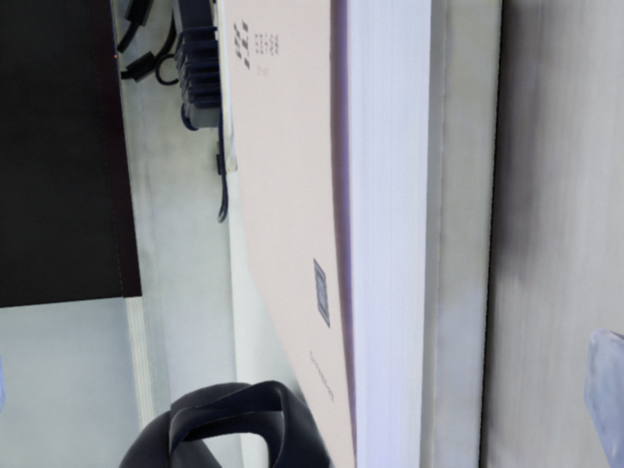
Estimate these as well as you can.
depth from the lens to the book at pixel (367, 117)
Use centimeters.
Close to 15.3 centimeters.
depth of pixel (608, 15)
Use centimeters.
Close to 18.0 centimeters.
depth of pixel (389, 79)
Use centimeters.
Close to 15.1 centimeters.
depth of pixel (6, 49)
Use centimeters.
Close to 50.5 centimeters.
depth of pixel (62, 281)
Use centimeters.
Close to 56.6 centimeters.
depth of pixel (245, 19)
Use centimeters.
Close to 27.3 centimeters.
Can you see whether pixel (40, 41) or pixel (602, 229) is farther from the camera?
I'd go with pixel (40, 41).
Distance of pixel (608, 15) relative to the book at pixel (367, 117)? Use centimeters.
roughly 7.8 centimeters
